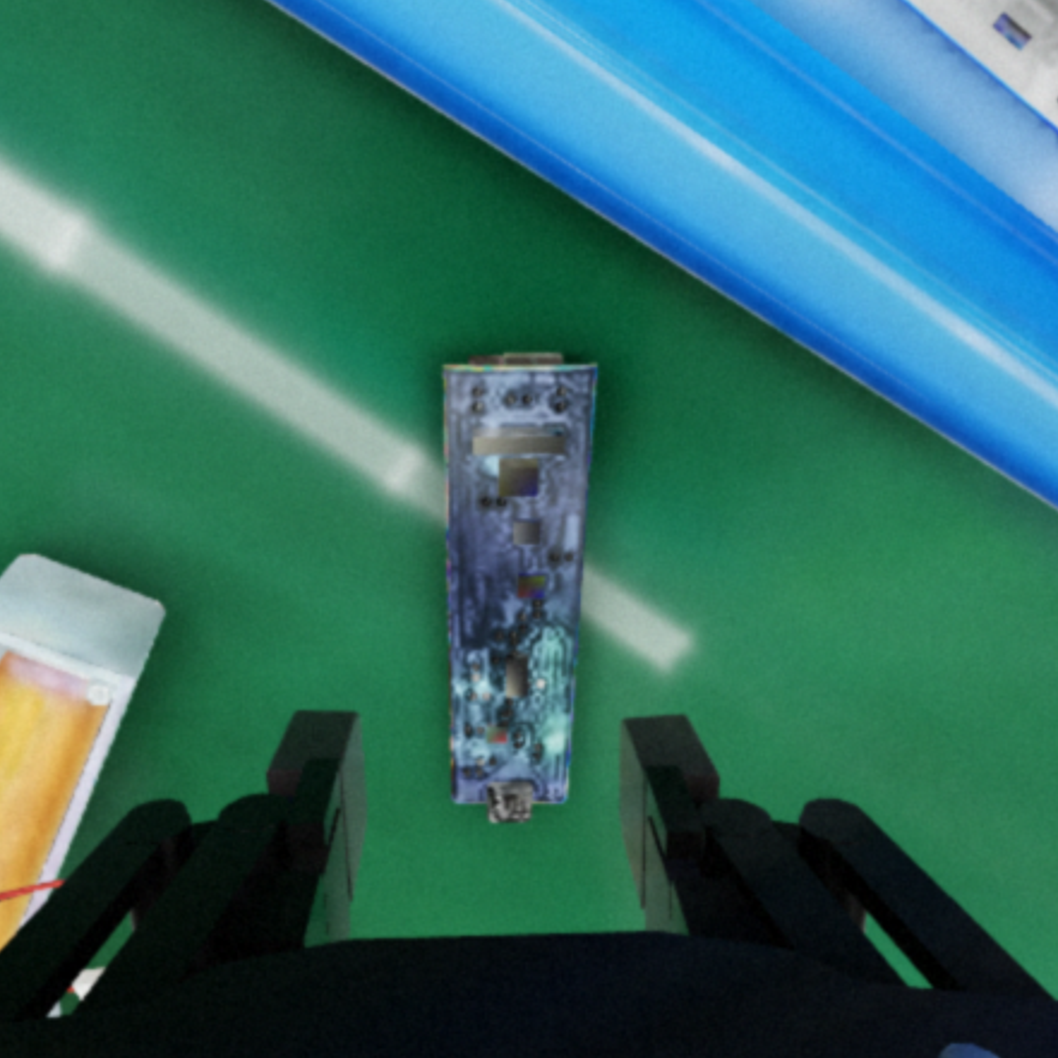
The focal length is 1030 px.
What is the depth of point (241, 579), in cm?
18.0
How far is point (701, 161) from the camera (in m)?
0.097
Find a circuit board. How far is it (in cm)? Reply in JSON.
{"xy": [538, 567], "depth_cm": 17.3}
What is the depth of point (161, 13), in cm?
13.4
